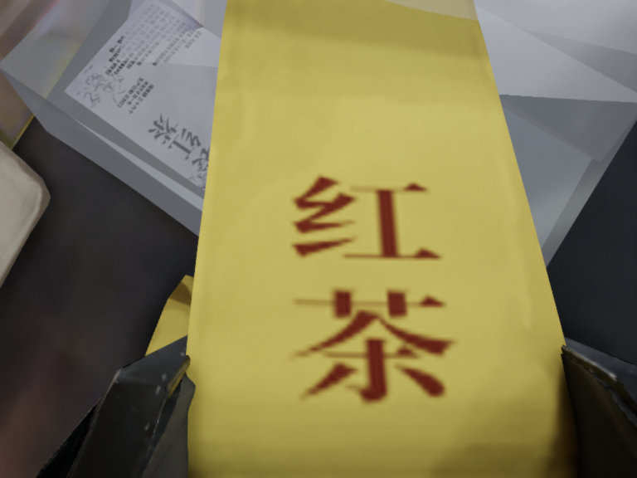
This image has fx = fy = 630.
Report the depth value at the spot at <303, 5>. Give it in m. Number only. 0.143
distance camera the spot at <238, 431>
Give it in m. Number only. 0.084
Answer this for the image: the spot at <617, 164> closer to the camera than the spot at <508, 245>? Nope
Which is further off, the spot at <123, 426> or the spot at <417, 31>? spot at <417, 31>
